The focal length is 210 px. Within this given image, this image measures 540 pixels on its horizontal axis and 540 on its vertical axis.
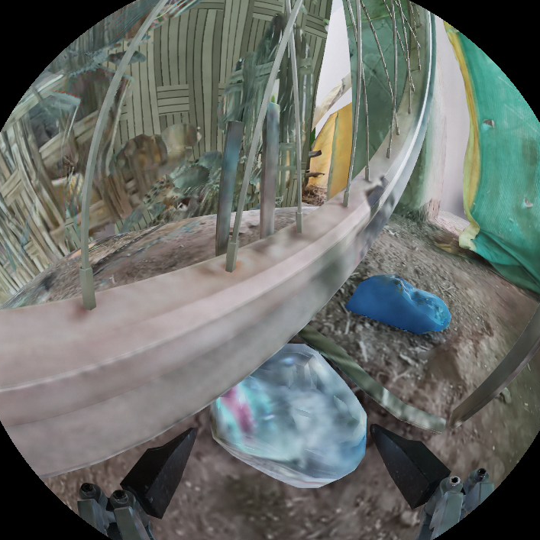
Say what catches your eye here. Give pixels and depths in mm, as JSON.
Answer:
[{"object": "crumpled blue wrapper", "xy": [374, 297], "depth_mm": 168}]

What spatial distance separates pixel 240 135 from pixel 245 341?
157mm

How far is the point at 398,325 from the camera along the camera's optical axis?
0.17 meters

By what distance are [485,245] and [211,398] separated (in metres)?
0.57

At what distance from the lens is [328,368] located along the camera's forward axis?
101mm

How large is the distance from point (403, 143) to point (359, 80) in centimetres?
14.0

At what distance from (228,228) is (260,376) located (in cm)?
13.6

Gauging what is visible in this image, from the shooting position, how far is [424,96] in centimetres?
15.1

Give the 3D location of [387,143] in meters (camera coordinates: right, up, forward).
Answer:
(0.119, 0.130, 0.167)

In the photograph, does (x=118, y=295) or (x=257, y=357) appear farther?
(x=257, y=357)

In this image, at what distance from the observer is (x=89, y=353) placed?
3.2 cm

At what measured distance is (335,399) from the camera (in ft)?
0.30

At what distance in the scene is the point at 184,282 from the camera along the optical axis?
0.201 ft

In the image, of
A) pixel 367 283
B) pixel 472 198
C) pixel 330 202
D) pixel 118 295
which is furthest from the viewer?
pixel 472 198

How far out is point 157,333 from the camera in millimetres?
45

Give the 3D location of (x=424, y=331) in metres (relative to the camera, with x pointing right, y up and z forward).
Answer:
(0.139, -0.055, 0.151)

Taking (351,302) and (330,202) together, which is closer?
(330,202)

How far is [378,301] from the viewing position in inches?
6.60
